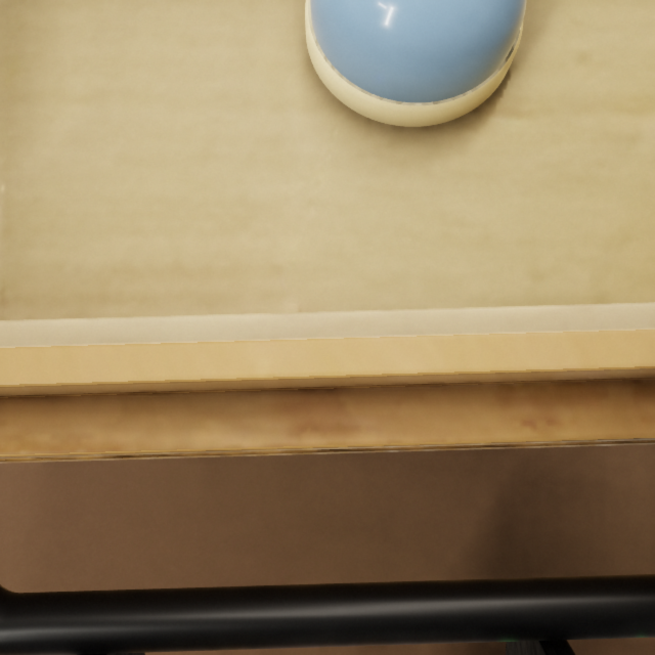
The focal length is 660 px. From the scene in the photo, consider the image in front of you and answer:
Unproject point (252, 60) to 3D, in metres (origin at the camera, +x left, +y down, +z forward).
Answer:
(0.024, -0.084, 0.209)

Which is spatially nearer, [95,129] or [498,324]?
[498,324]

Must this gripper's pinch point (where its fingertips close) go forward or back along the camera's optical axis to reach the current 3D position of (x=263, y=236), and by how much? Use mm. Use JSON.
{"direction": "forward", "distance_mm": 31}

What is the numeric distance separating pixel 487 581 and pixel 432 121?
0.133 metres

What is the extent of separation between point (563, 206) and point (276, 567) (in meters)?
0.272

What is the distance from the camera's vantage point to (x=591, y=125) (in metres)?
0.204

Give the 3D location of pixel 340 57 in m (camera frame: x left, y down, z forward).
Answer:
(-0.004, -0.076, 0.187)

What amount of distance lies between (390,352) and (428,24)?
4.67 inches

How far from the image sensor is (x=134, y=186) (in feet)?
0.659

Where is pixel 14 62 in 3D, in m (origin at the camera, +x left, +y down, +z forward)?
(0.098, -0.083, 0.209)

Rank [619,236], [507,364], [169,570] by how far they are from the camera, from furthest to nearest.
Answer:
1. [169,570]
2. [619,236]
3. [507,364]

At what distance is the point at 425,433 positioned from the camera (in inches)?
3.72

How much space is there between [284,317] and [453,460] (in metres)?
0.289

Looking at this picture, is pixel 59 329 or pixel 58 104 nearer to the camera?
pixel 59 329

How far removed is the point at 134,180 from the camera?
201 mm

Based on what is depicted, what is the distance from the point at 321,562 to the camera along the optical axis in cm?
38.2

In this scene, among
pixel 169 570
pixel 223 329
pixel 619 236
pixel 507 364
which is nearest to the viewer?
pixel 507 364

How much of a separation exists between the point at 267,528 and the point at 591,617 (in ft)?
0.931

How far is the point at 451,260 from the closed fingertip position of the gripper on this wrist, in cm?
10.0

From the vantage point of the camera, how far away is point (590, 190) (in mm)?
200

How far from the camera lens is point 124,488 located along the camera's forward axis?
391 mm

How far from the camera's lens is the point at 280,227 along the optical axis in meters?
0.198

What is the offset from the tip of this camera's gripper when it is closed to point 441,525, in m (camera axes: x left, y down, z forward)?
(-0.067, 0.047, 0.219)

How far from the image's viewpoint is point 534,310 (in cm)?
12.9

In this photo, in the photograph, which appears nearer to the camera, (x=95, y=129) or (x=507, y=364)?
(x=507, y=364)

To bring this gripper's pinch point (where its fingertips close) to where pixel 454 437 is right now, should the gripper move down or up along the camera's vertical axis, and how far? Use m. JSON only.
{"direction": "up", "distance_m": 0.053}

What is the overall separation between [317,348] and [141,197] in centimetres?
13.2
